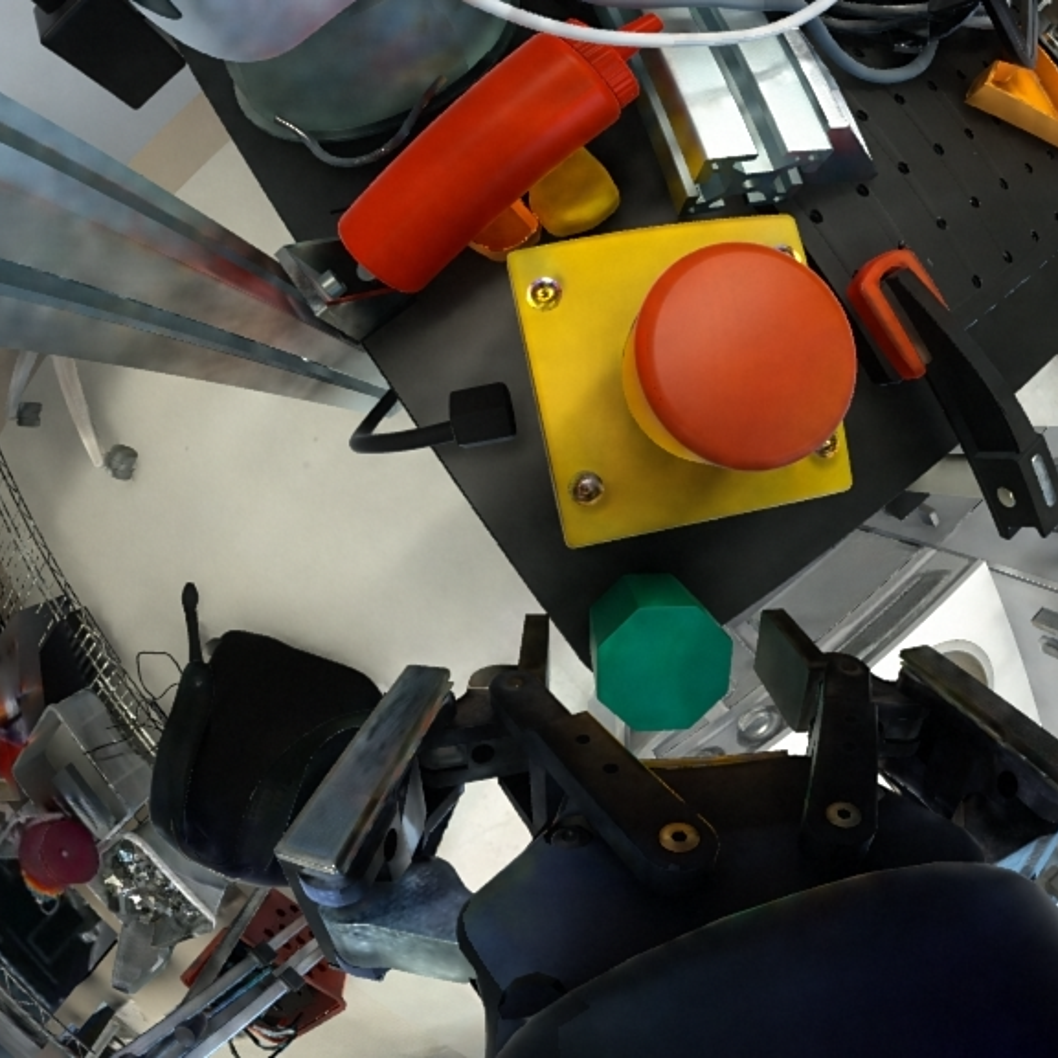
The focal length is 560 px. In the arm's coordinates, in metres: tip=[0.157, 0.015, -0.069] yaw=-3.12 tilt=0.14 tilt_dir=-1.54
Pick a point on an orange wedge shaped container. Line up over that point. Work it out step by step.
Orange wedge shaped container: pixel (1014, 87)
Going straight down, the gripper lands at: (646, 617)
Offset right in the image ≈ 0.179 m
Offset up in the image ≈ 0.233 m
Image right, in the arm's axes = (cos(yaw), sin(yaw)) = (cos(-3.12), sin(-3.12)) = (-1.000, -0.022)
Image up, in the arm's axes = (-sin(yaw), cos(yaw)) = (0.022, -1.000)
Move = offset right × image right + offset up × image up = 0.179 × (-1.000, -0.022) + 0.233 × (0.022, -1.000) = (-0.174, -0.237) m
Goal = tip + move = (0.157, 0.015) + (-0.174, -0.237) = (-0.017, -0.222) m
Length of the move = √((-0.174)² + (-0.237)²) = 0.294 m
Lined up before moving (within 0.02 m)? 0.294 ≥ 0.02, so no
